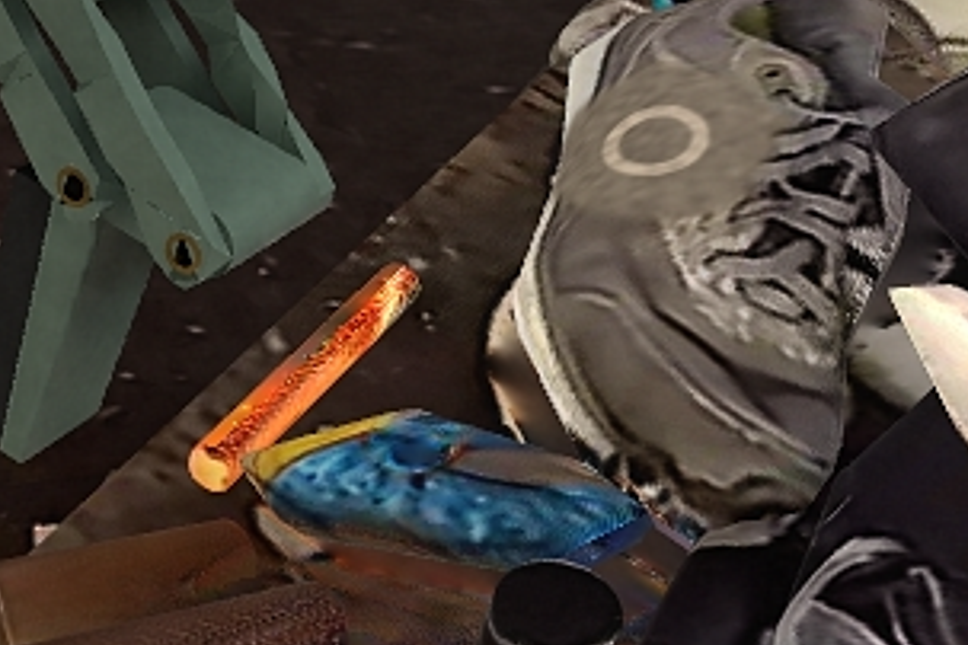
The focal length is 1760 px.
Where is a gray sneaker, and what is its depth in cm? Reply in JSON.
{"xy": [698, 407], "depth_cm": 45.6}
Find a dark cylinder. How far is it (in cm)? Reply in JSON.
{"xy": [563, 621], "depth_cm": 37.8}
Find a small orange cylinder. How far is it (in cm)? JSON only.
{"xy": [282, 413], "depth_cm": 47.8}
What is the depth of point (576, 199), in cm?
52.0
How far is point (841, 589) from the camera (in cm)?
41.3
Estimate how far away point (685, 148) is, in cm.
51.2
